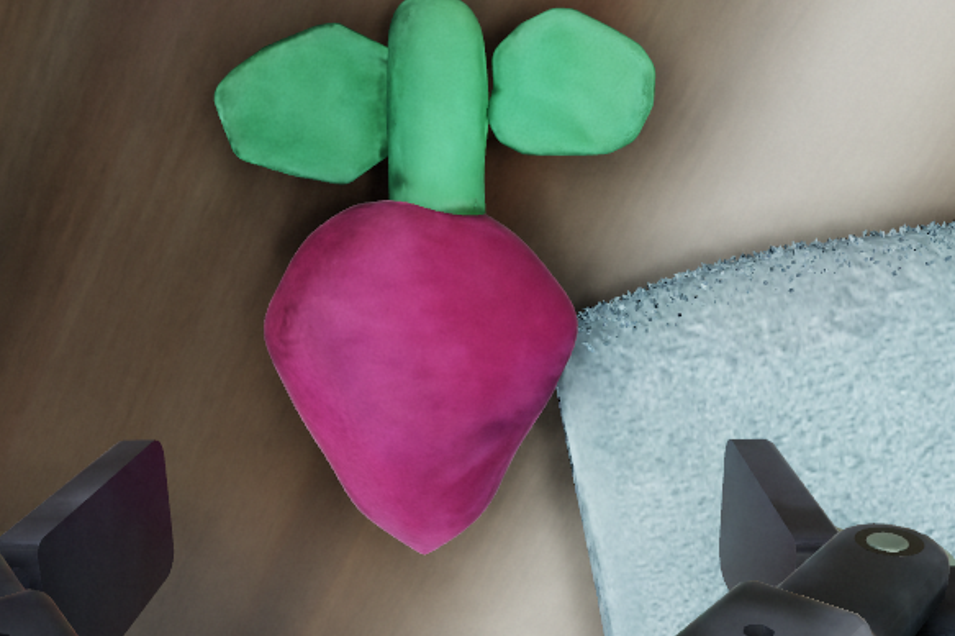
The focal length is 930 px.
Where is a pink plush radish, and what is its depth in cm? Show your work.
Position in the image: (418, 440)
Edge pixels: (319, 448), (465, 3)
Size in the image = √((465 − 319)² + (448 − 3)²) = 468 px
Actual size ≈ 9.4 cm
Depth = focal length × actual size / size in the image = 930 × 9.4 / 468 = 18.7 cm
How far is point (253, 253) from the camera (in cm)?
21.1
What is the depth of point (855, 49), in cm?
20.0
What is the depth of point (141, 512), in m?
0.133
